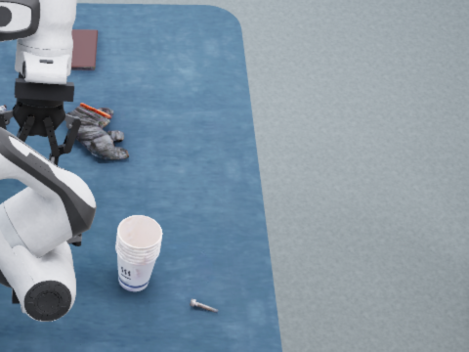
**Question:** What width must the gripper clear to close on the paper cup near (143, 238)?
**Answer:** 0.07 metres

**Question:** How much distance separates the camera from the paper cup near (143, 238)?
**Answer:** 2.82 metres

